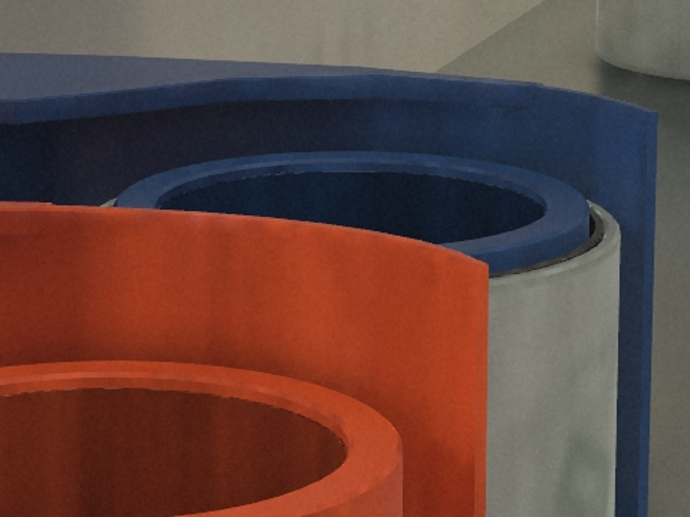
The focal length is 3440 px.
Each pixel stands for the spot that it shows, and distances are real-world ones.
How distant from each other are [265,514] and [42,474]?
0.216 ft

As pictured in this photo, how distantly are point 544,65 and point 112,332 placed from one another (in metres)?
0.524

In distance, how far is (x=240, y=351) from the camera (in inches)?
18.31

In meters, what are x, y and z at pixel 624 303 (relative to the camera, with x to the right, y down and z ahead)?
(0.045, 0.007, 0.558)

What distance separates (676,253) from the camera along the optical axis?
765mm

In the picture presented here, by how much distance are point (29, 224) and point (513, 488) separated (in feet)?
0.294

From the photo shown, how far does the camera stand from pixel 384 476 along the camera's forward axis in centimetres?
40.7

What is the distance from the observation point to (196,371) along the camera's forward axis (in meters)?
0.449

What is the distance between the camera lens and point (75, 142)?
594mm

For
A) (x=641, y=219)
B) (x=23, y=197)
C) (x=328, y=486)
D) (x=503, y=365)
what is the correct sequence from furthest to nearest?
(x=23, y=197), (x=641, y=219), (x=503, y=365), (x=328, y=486)

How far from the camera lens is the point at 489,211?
555 mm

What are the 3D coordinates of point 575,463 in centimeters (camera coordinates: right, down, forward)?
(3.5, 3.1, 51.9)

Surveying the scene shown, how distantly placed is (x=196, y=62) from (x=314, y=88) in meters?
0.024

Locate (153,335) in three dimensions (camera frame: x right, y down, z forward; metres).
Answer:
(-0.026, 0.010, 0.468)

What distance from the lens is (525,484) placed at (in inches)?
20.12

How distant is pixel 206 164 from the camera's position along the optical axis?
0.560 meters

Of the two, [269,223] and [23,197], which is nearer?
[269,223]

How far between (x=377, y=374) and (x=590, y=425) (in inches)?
2.93

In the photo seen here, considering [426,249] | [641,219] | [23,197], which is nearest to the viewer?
[426,249]

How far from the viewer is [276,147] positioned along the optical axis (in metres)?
0.587

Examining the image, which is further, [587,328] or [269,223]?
[587,328]

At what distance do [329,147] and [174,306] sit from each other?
12.2 centimetres
